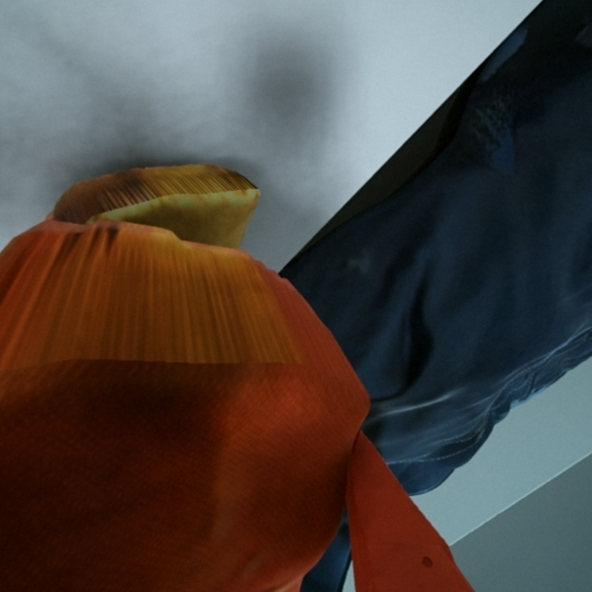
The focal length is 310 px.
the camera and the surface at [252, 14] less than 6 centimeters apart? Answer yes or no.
No
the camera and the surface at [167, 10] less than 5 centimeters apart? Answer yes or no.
No
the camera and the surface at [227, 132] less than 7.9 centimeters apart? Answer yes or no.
No
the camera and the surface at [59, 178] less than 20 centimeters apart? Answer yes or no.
Yes
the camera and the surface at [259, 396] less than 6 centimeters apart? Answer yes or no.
Yes
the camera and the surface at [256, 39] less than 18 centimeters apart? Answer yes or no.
Yes
